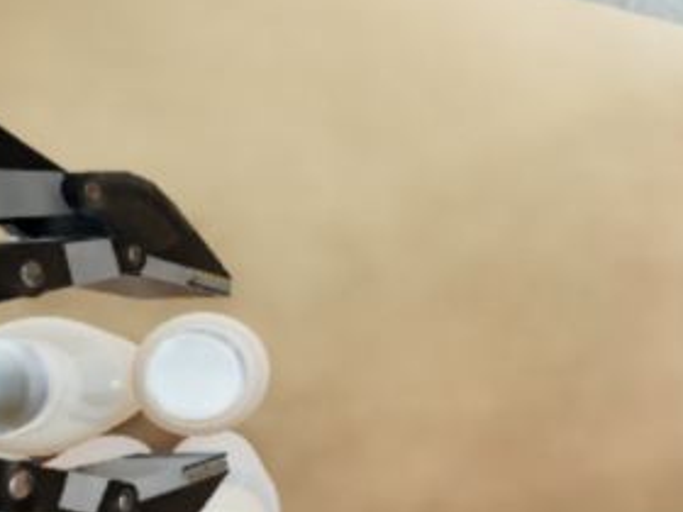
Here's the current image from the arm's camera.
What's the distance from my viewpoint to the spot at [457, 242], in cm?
45.6 cm.

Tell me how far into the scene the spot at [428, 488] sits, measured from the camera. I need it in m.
0.409 m.

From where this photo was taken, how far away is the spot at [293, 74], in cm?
45.5 cm.

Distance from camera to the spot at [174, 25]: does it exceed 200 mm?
Yes.

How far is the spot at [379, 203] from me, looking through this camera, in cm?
44.8 cm.

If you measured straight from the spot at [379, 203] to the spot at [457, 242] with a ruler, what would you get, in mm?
73 mm.

